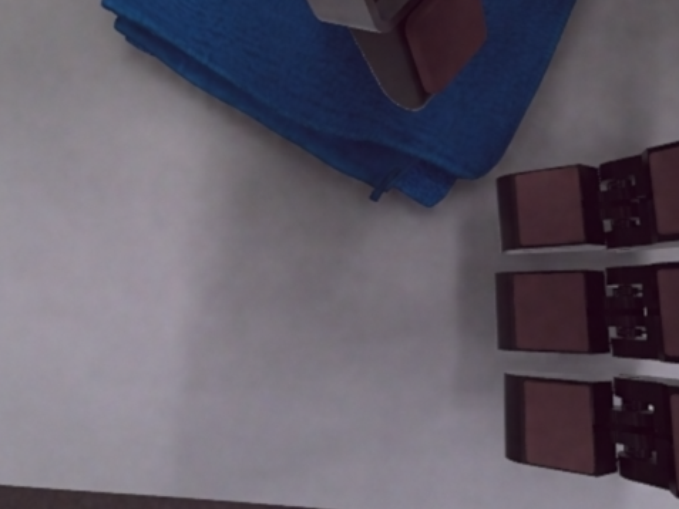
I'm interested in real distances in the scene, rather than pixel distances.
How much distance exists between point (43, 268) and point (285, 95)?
12.3 centimetres

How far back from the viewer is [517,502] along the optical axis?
187mm

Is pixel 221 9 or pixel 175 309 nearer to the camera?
pixel 221 9

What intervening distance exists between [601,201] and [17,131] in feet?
0.740

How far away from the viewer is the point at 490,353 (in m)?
0.186

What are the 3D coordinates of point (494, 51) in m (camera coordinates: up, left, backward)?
(0.075, -0.058, -0.160)

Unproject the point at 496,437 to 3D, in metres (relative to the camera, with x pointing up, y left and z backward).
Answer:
(-0.076, -0.066, -0.187)

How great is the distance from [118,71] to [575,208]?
0.184m

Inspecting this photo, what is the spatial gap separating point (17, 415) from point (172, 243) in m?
0.095

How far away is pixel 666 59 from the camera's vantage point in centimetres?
18.0

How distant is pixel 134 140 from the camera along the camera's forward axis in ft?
0.622

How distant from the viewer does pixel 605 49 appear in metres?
0.181

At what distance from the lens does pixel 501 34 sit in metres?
0.163

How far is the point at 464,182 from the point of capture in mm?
185

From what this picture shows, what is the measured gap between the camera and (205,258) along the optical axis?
0.190 metres

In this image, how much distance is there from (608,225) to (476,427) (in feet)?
0.333

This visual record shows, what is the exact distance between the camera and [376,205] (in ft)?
0.611

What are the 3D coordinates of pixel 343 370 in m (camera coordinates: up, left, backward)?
(-0.048, -0.002, -0.189)

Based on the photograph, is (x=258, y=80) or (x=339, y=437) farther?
(x=339, y=437)

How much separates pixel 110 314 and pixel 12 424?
0.060m
